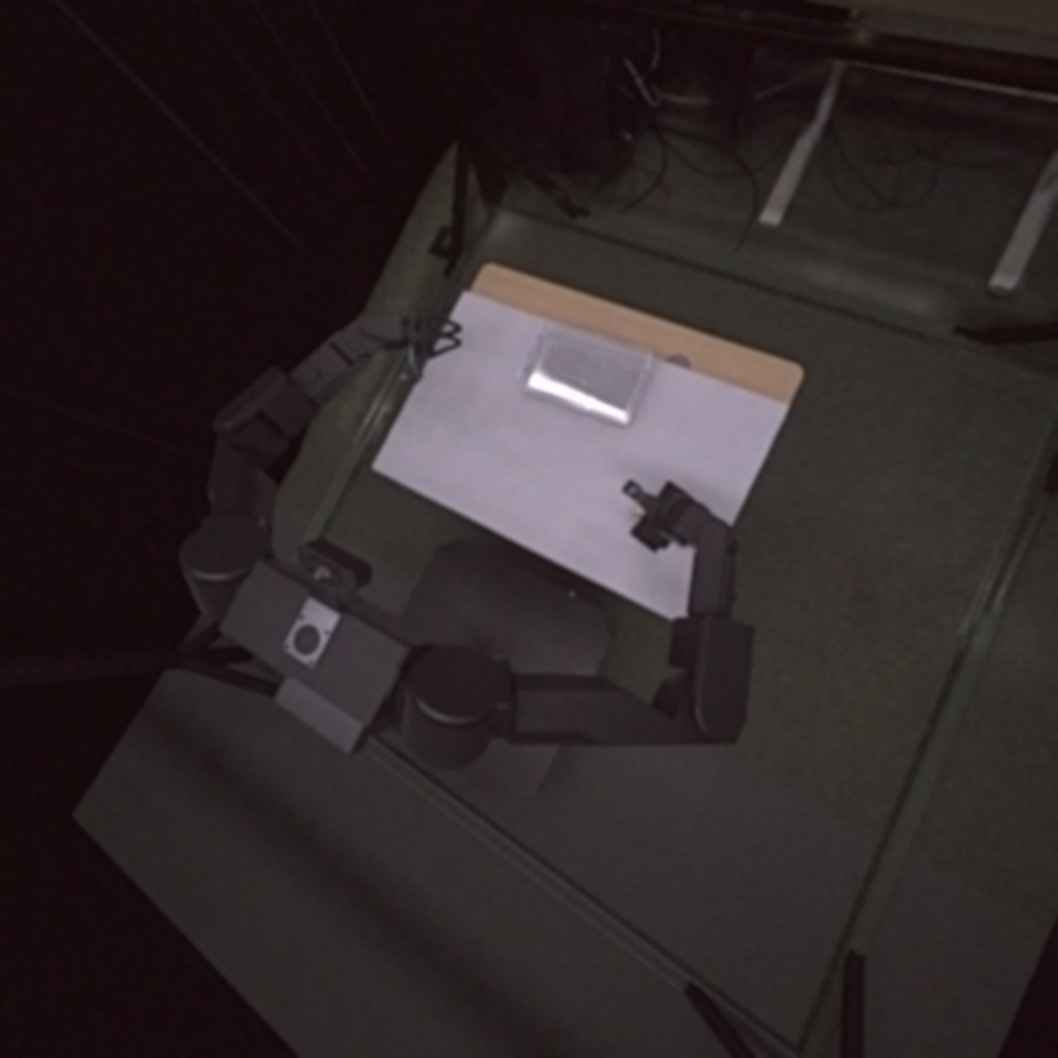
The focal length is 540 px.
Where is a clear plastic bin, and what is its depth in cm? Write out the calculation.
Pixel: (620, 367)
Opposite edges: (571, 409), (598, 333)
Span in pixels = √((598 − 571)² + (409 − 333)²) = 81 px
Actual span ≈ 17.1 cm
Distance from the camera = focal length × actual span ÷ span in pixels = 540 × 17.1 ÷ 81 = 114.0 cm
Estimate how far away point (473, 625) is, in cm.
160.1
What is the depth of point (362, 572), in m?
0.664
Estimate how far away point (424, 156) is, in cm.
214.8
